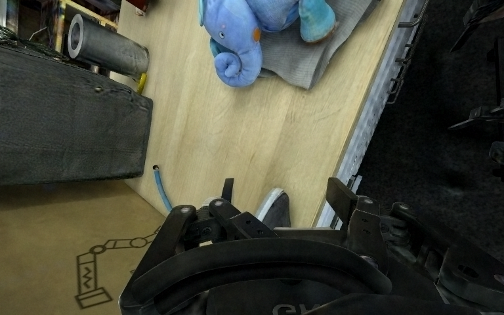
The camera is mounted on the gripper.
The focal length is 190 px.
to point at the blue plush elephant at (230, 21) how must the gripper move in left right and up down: Left by 49 millimeters, then up by 168 millimeters
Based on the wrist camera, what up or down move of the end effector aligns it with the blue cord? Down by 165 millimeters
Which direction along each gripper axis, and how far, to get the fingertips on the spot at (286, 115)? Right by 43 millimeters, then up by 39 millimeters, then forward by 189 millimeters
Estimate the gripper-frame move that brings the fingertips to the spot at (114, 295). Left by 229 millimeters, then down by 213 millimeters, then forward by 59 millimeters
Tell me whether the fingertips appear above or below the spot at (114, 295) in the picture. Above
